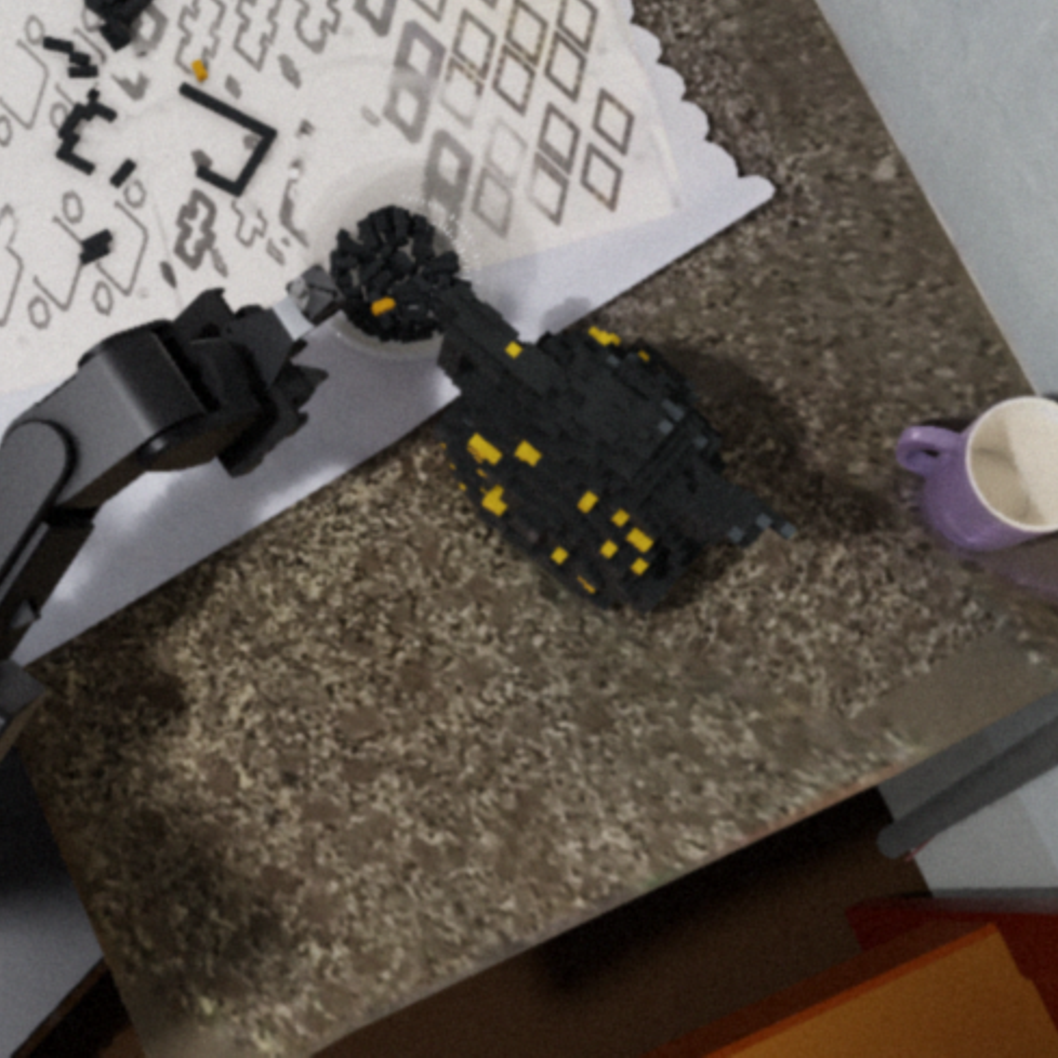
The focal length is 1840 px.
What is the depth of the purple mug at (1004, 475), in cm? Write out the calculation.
Actual size ≈ 9.0 cm
Opposite edges: (985, 411), (1024, 540)
Size in pixels = sqrt((1024 - 985)^2 + (540 - 411)^2) = 135 px
Distance from the camera = focal length * actual size / size in pixels = 1840 * 9.0 / 135 = 122.7 cm
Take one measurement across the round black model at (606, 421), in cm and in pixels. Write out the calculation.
Actual size ≈ 16.9 cm
Opposite edges: (476, 512), (679, 371)
Size in pixels = sqrt((679 - 476)^2 + (512 - 371)^2) = 247 px
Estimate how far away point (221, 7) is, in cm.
137.4
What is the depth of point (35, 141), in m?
1.345
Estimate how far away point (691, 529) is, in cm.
112.2
